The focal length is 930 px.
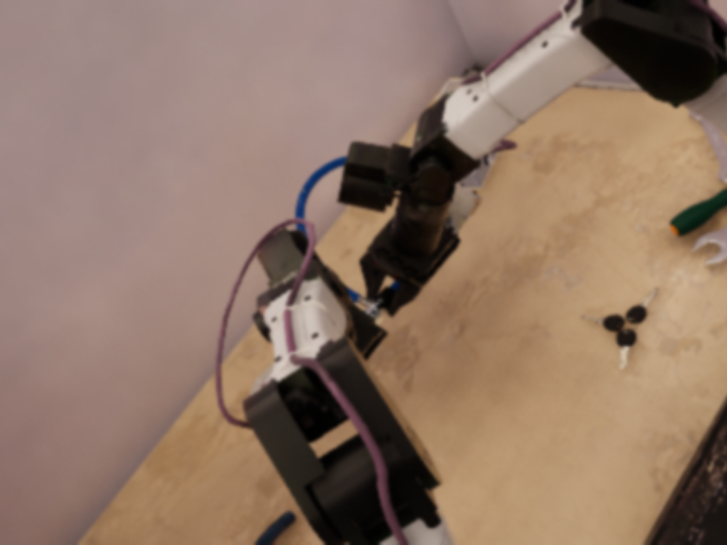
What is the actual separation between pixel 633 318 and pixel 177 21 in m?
0.70

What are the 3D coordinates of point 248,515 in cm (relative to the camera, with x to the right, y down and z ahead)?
(-14.5, 30.8, 117.6)

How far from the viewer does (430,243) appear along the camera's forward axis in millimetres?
1052

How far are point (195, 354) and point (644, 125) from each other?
2.383 ft

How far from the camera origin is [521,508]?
1.00 meters

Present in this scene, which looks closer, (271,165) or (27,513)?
(27,513)

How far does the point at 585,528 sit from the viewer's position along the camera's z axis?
3.135ft

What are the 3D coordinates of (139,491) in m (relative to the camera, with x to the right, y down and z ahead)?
(-0.314, 0.306, 1.298)

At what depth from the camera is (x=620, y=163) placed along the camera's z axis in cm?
128.5

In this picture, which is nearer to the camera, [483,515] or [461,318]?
[483,515]

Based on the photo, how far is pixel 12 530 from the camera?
48.34 inches

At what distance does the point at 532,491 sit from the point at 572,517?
0.186ft

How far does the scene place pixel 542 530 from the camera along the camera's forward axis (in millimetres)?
977

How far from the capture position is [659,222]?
3.878 ft

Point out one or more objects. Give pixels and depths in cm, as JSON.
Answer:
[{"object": "black headed keys", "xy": [618, 322], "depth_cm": 110.2}, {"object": "green screwdriver", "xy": [699, 218], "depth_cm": 112.7}]

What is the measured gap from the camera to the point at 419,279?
1064 millimetres

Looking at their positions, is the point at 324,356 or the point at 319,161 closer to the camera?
the point at 324,356

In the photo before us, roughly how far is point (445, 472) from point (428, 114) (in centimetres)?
41.5
